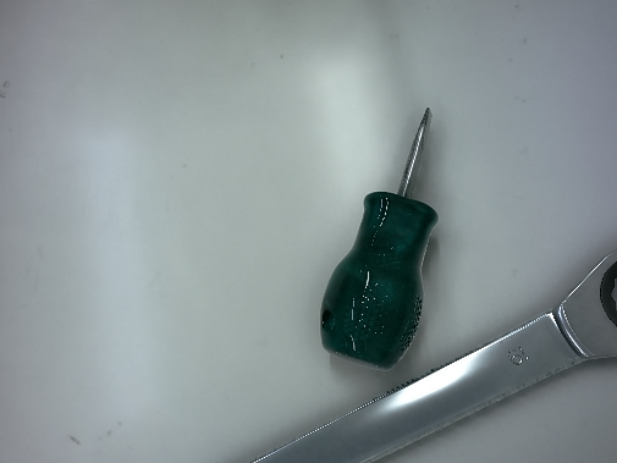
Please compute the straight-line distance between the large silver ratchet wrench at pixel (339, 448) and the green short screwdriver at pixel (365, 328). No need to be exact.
5cm
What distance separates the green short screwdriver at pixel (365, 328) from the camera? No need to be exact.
19cm
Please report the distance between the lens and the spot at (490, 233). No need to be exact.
23cm
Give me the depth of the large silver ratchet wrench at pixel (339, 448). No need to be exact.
21cm
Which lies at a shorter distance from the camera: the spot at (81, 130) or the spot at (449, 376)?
the spot at (449, 376)
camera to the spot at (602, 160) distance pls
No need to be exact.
23cm
